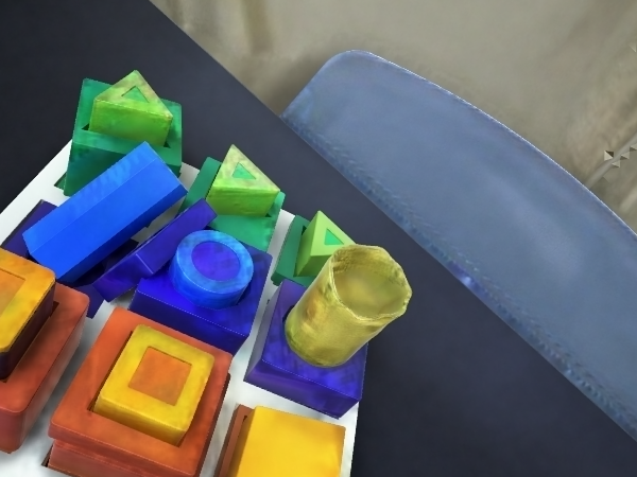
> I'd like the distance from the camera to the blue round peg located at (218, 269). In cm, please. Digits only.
24.8
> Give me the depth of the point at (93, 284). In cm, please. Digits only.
25.5
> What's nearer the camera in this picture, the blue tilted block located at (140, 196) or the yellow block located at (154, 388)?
yellow block
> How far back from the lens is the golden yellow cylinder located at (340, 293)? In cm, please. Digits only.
25.8
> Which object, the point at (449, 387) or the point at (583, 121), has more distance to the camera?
point at (583, 121)
